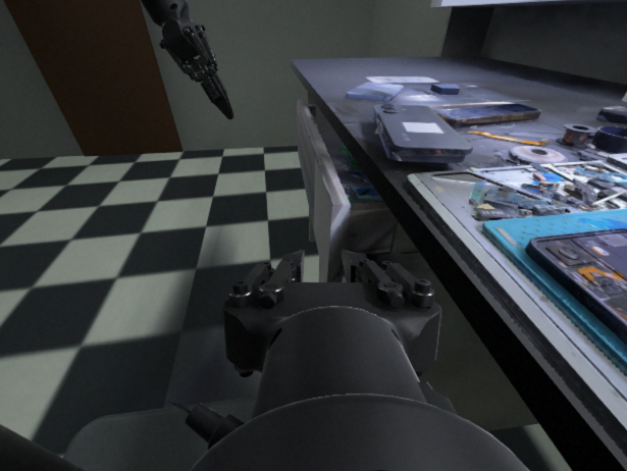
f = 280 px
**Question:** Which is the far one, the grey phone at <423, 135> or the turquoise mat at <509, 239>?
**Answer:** The grey phone

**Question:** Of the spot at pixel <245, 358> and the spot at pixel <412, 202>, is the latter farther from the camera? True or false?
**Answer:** True

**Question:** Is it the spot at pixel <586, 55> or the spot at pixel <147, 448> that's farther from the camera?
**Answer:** The spot at pixel <586, 55>

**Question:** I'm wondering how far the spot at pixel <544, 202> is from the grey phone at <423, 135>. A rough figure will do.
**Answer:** Approx. 0.13 m

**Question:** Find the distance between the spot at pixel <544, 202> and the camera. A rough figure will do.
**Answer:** Approx. 0.22 m

